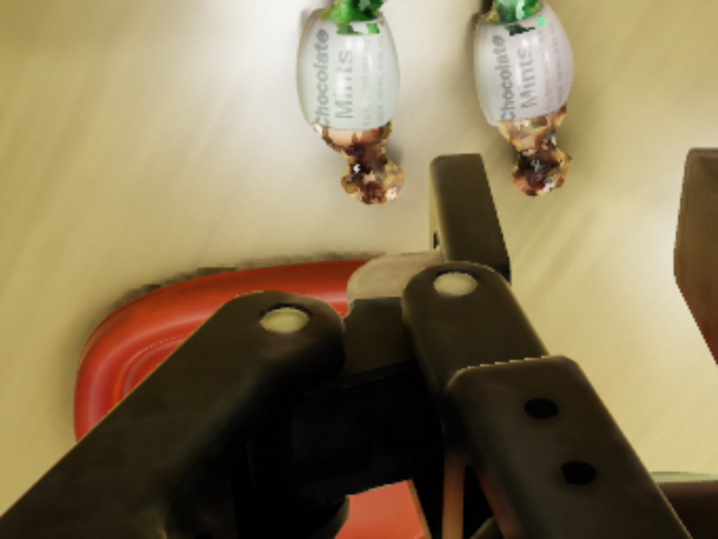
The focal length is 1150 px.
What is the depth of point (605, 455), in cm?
9.2
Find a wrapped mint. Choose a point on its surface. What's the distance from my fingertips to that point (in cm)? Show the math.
Where the fingertips would meet: pixel (574, 208), depth ≈ 17.1 cm
Wrapped mint: pixel (519, 93), depth ≈ 23.6 cm
Forward = object depth − fingertip depth = 23.6 − 17.1 = 6.5 cm
Right of the fingertips ≈ -0.1 cm
Down from the fingertips ≈ -2.9 cm
Straight-line distance = √(forward² + right² + down²) = √(6.5² + (-0.1)² + (-2.9)²) = 7.1 cm
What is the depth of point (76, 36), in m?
0.238
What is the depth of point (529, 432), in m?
0.095
